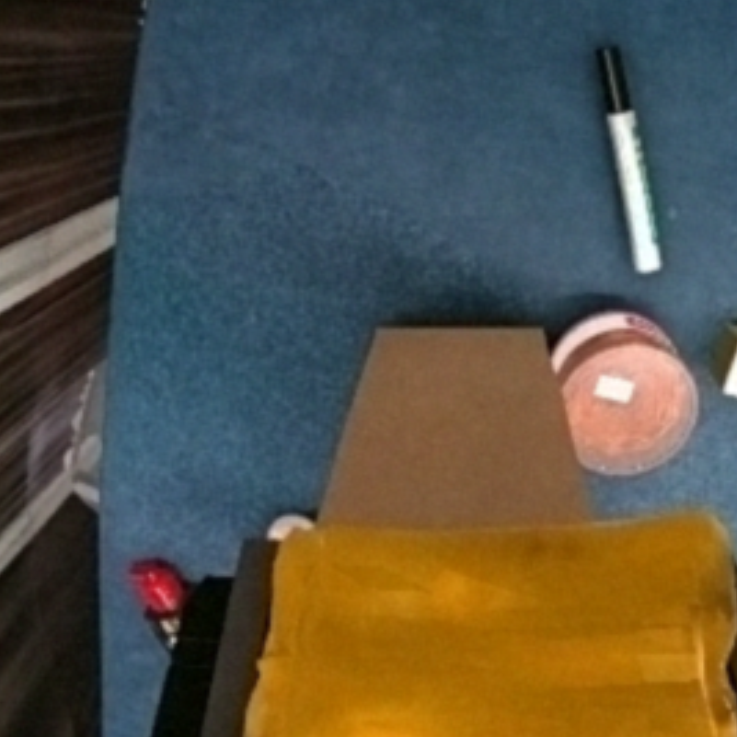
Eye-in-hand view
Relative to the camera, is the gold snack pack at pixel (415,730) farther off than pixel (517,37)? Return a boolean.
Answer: False
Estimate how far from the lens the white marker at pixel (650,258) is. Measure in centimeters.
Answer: 47.6 cm.
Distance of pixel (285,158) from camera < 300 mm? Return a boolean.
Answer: False
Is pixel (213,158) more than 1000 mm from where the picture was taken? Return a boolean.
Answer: False
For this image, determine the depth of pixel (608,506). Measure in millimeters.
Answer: 562 mm.
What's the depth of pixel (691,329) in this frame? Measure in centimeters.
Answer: 50.7 cm.
